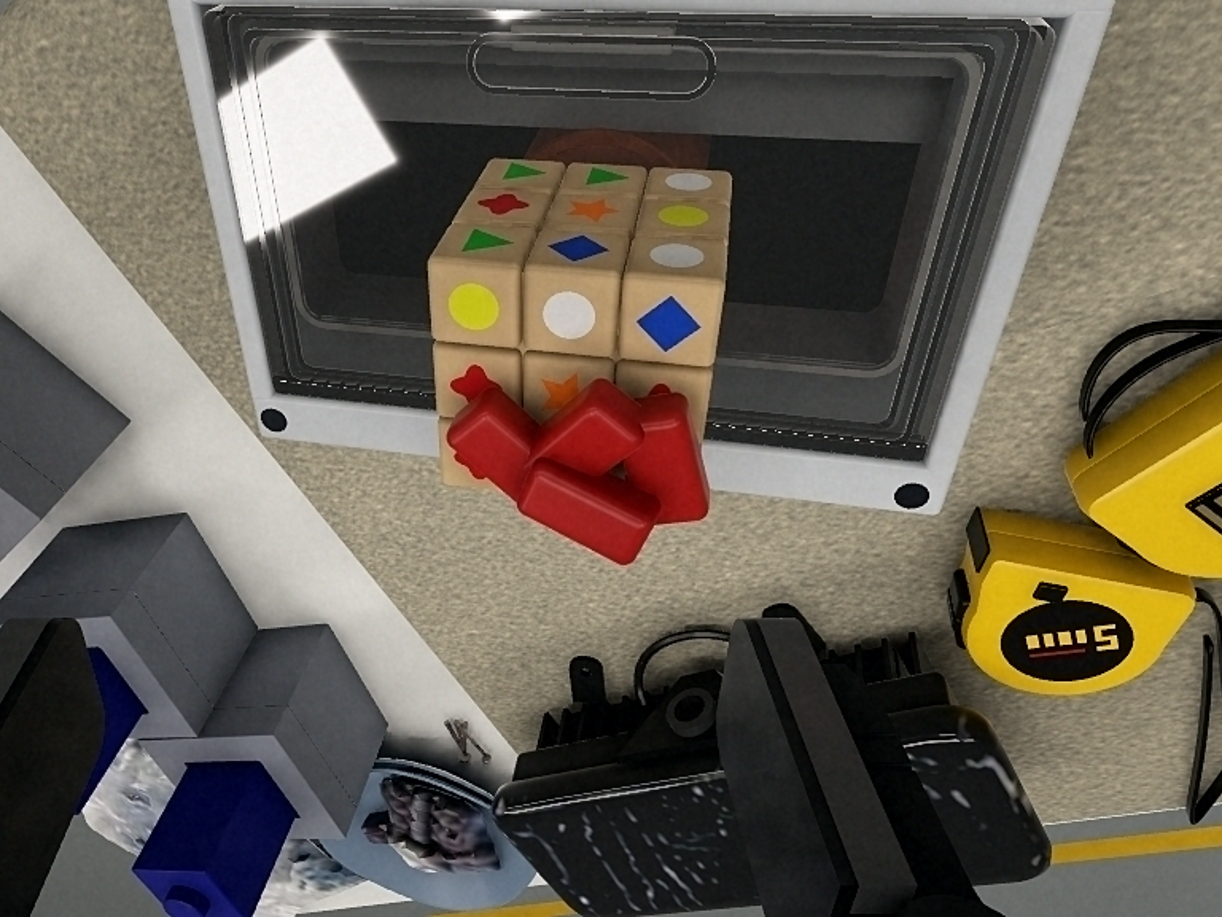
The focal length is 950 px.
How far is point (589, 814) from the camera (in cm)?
41.8
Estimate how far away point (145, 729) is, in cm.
51.8
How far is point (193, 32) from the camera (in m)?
0.214
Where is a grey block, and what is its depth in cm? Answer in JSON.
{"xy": [330, 757], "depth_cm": 53.5}
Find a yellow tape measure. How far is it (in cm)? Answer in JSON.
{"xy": [1068, 585], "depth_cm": 32.3}
